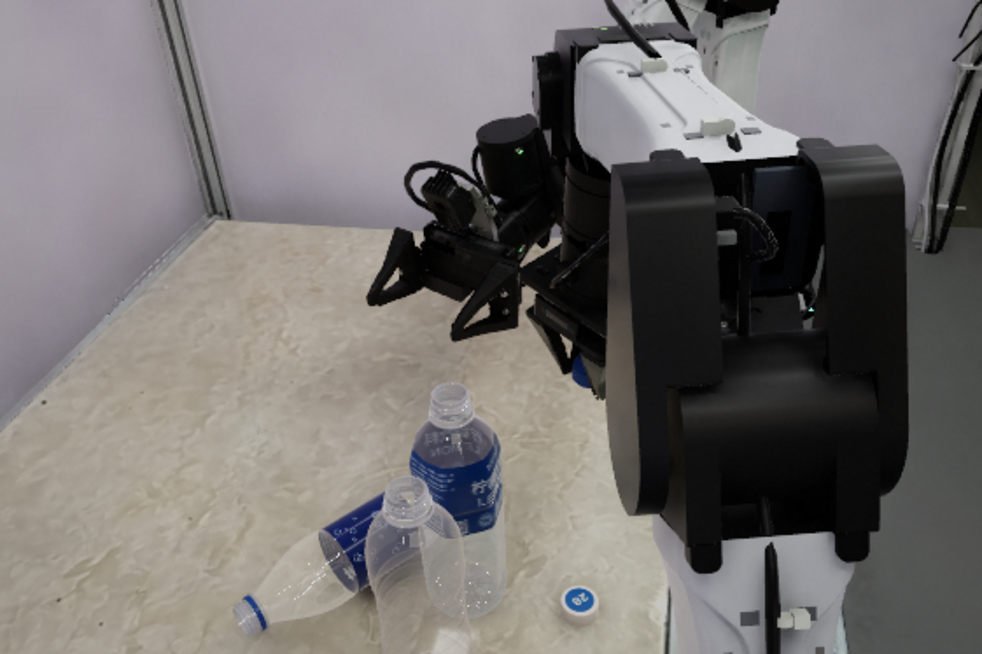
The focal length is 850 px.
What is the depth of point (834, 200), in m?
0.270
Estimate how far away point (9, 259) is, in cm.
95.5
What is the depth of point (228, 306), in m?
1.083
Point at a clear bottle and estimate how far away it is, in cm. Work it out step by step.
Pixel: (412, 532)
Edge pixels: (376, 603), (465, 591)
Apparent span = sqrt((465 - 376)**2 + (603 - 591)**2) = 90 px
Actual span ~ 5.8 cm
Depth = focal length * actual span / apparent span = 850 * 5.8 / 90 = 54.8 cm
